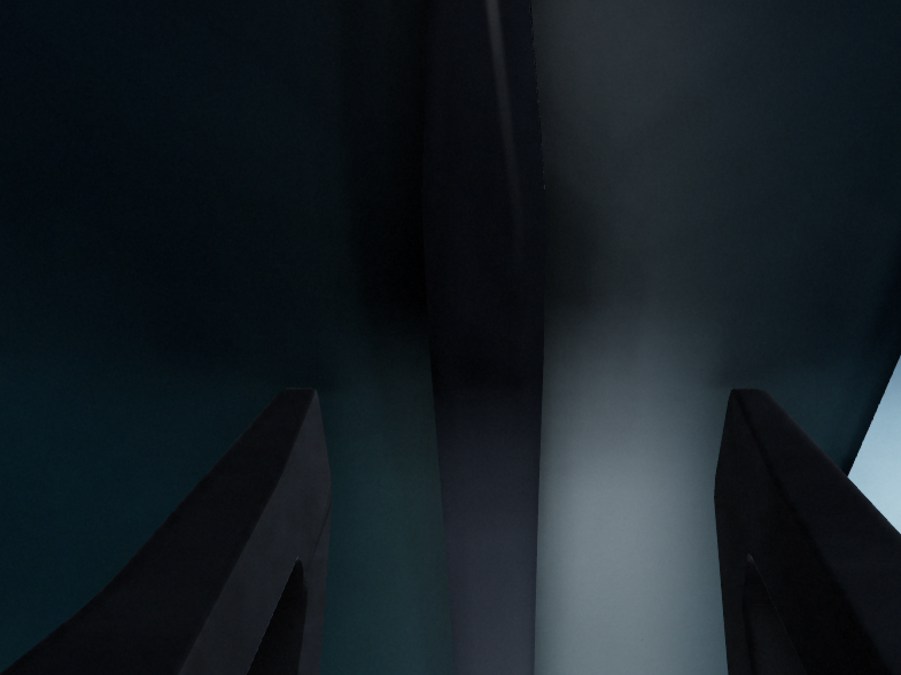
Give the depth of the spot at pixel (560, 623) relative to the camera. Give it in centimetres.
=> Roughly 14.2 cm from the viewpoint.
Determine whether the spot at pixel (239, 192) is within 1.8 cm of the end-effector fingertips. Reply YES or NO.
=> NO
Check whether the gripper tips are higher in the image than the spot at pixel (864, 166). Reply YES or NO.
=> NO.
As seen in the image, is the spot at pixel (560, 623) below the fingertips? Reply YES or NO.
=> YES.
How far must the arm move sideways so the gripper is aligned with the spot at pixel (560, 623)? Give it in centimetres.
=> My estimate is 0.5 cm to the right.
